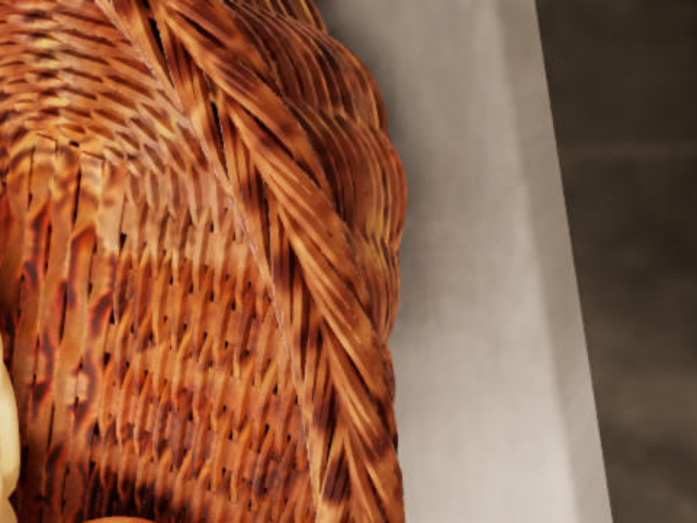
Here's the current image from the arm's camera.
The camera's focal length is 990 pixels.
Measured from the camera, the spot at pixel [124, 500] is 0.25 meters away.
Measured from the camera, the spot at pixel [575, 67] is 0.97 meters away.
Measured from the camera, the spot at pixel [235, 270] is 0.22 meters away.
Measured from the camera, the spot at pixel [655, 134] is 0.95 meters away.
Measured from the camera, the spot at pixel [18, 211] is 0.25 meters away.
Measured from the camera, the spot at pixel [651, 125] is 0.95 meters away.
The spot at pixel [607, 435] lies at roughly 1.04 meters from the camera.
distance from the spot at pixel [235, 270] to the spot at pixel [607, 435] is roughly 0.89 meters
